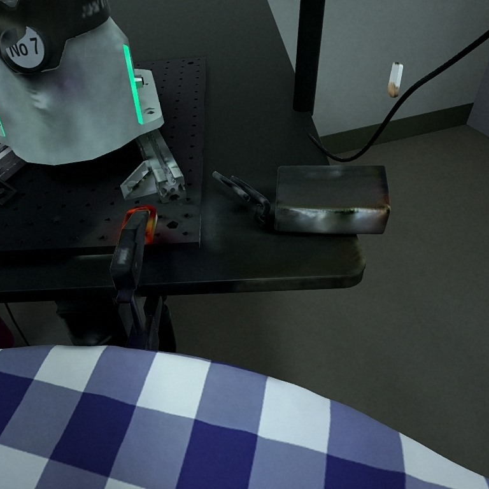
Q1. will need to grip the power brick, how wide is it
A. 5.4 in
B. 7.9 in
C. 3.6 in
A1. C

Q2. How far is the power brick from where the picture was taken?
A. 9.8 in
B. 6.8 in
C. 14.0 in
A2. C

